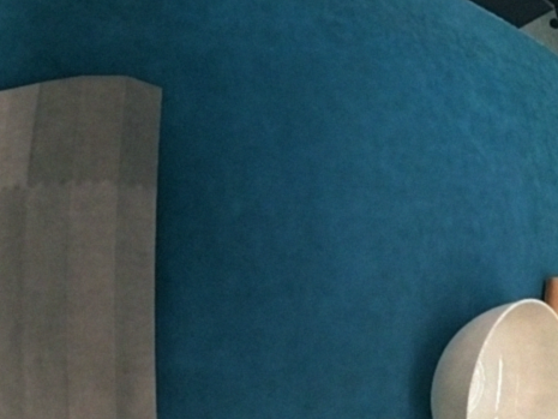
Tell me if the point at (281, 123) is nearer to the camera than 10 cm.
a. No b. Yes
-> a
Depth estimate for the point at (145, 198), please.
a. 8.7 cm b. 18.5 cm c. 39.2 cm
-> b
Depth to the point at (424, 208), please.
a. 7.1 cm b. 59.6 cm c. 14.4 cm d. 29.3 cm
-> d
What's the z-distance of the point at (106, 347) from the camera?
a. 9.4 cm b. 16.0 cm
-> b
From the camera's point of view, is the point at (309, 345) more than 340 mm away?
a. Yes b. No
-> b
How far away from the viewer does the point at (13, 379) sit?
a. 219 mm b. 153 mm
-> b
